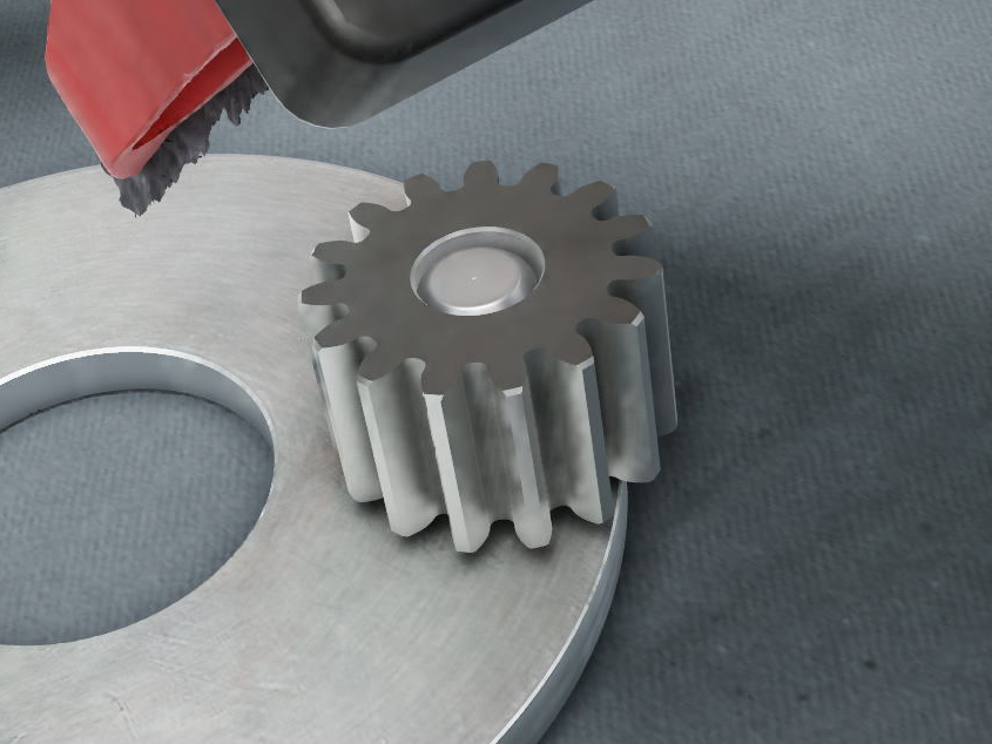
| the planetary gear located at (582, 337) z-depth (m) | 0.225 |
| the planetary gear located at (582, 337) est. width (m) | 0.041 |
